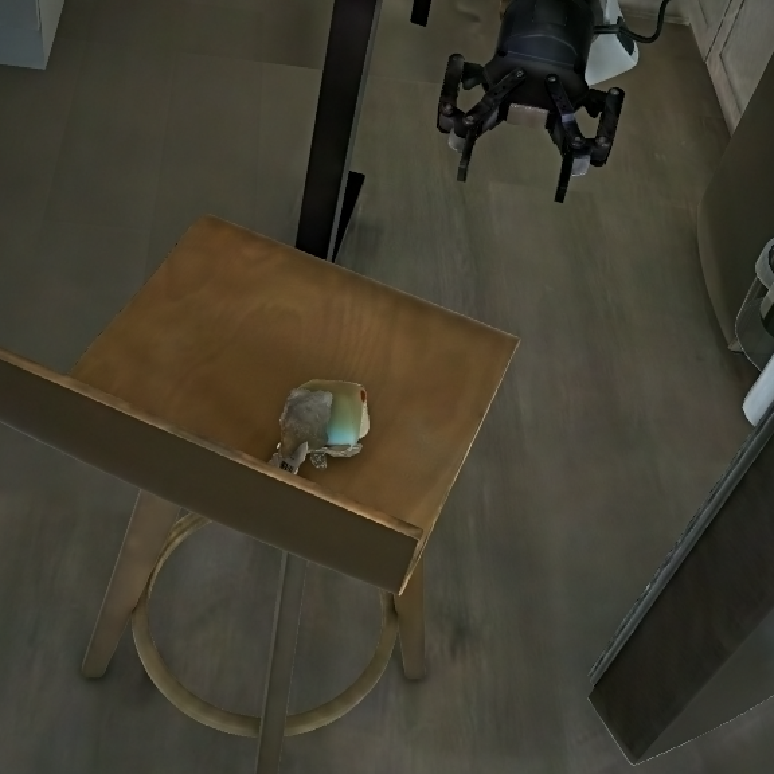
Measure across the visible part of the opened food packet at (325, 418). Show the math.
True size ≈ 7.4 cm
Endpoints: (314, 464), (335, 380)
Size in pixels = √((335 − 314)² + (464 − 380)²) = 87 px
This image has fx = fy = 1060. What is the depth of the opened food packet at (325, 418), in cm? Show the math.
Depth = focal length × true size / size in pixels = 1060 × 7.4 / 87 = 90.2 cm
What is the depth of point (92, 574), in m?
1.452
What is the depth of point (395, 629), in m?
1.283
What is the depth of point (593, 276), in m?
2.043
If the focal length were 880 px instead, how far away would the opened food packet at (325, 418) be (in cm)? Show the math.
Depth = focal length × true size / size in pixels = 880 × 7.4 / 87 = 74.9 cm
